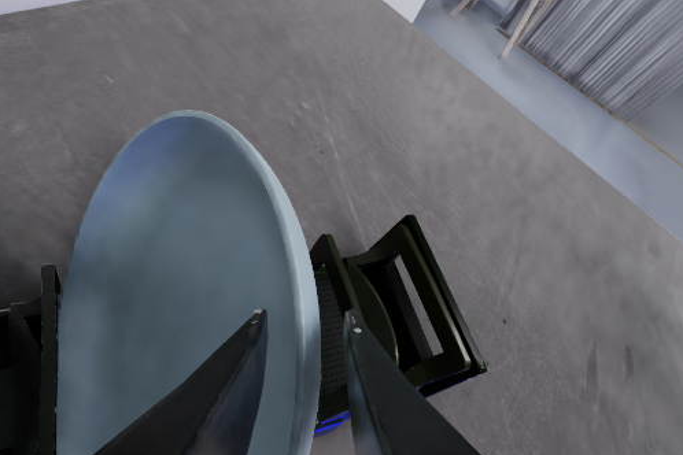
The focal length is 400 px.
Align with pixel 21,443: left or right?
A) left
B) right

A

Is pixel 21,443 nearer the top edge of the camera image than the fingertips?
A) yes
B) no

B

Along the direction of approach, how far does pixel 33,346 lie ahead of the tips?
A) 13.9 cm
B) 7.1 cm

B

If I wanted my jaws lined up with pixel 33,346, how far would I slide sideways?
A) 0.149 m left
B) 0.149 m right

A

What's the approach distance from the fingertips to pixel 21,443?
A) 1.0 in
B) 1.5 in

B

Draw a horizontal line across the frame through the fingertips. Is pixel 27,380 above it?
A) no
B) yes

A

